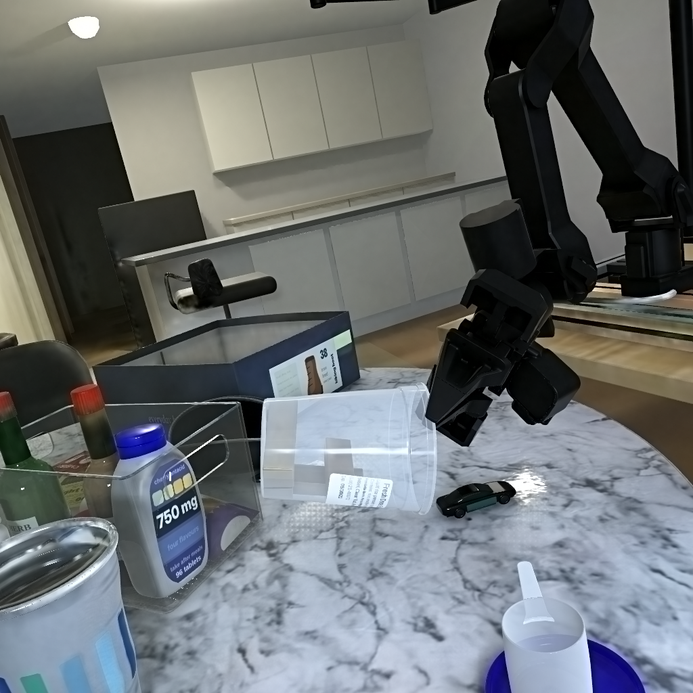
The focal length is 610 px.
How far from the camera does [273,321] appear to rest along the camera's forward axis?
1.090m

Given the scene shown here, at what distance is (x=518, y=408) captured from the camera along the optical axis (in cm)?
56.6

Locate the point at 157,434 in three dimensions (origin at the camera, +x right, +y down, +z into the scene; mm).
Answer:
(-154, 72, 498)

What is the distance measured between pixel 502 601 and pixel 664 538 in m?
0.140

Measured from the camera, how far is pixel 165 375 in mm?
847

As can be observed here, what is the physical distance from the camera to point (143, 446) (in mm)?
490

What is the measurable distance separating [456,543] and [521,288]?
0.218 m

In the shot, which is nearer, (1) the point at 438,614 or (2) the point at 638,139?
(1) the point at 438,614

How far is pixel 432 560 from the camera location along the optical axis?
497 millimetres

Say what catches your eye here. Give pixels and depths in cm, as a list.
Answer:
- small translucent cup (530, 641): 36.8 cm
- black toy car (459, 499): 54.8 cm
- translucent container (389, 468): 48.7 cm

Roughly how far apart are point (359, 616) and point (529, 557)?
14.0 cm

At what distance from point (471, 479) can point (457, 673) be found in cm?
24.8

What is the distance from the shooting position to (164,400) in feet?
2.848

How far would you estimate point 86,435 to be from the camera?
510 millimetres

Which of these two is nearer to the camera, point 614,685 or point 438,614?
point 614,685

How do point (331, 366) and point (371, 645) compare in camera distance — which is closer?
point (371, 645)

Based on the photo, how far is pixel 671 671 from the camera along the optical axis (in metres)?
0.353

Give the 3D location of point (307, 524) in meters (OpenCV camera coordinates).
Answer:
(-0.037, 0.172, 0.590)
